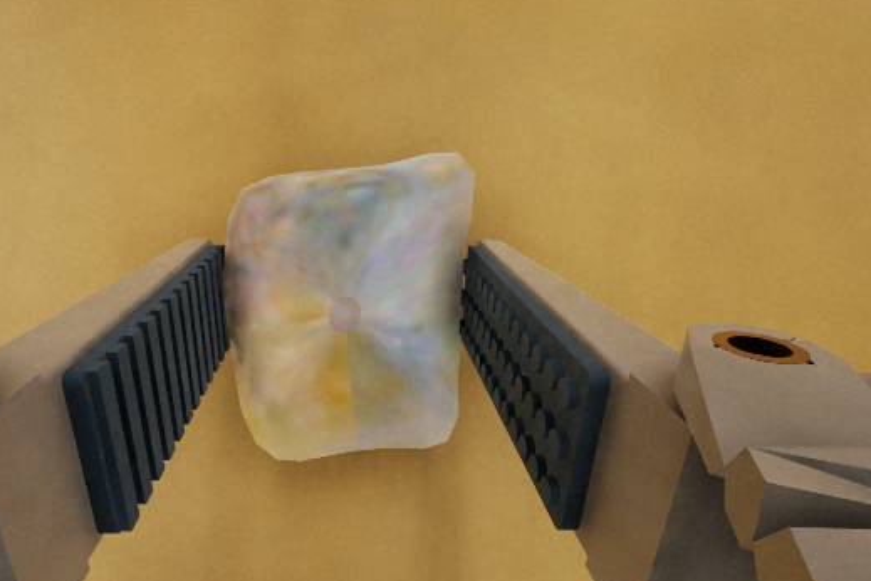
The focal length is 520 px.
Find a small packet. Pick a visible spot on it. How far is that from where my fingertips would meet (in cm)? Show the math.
Where the fingertips would meet: pixel (345, 290), depth: about 10.2 cm
Small packet: pixel (334, 350), depth: about 9.5 cm
Forward = object depth - fingertip depth = 9.5 - 10.2 = -0.7 cm
Right of the fingertips: about -0.2 cm
Down from the fingertips: about 1.2 cm
Distance = sqrt(forward^2 + right^2 + down^2) = sqrt((-0.7)^2 + (-0.2)^2 + 1.2^2) = 1.4 cm
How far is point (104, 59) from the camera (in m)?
0.145
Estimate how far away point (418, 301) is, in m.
0.094
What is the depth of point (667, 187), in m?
0.142
